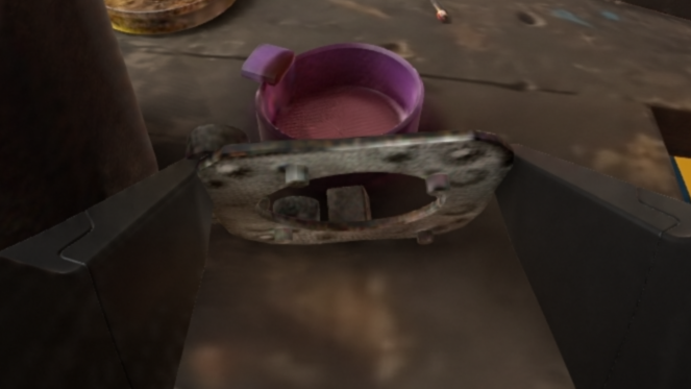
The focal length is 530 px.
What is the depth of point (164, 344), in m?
0.073
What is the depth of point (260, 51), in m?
0.173
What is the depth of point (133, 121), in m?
0.136
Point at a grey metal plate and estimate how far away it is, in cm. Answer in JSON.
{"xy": [258, 173], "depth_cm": 9.3}
